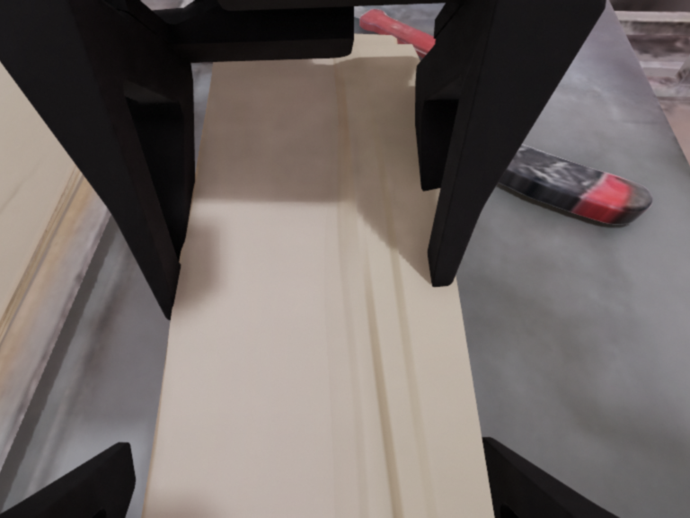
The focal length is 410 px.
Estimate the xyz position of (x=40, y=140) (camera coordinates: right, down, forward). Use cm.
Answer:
(-21.3, -8.3, 27.1)

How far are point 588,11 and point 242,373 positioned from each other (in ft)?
0.326

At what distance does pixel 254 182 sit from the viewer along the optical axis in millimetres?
126

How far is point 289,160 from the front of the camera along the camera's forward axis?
131 millimetres

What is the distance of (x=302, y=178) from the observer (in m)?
0.128

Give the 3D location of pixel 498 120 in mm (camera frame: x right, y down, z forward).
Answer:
(30, -27, 84)

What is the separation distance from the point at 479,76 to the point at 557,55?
14mm

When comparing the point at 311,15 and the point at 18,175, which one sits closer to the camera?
the point at 311,15

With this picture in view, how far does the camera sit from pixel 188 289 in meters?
0.106

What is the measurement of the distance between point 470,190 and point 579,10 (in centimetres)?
3.6

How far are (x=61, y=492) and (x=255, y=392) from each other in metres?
0.041

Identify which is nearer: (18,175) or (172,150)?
(172,150)

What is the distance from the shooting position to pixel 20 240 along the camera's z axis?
232 millimetres

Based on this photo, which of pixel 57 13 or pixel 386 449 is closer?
pixel 57 13

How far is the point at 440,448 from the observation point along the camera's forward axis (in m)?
0.089

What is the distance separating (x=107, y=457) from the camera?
0.297 ft

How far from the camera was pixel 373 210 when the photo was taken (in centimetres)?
12.0
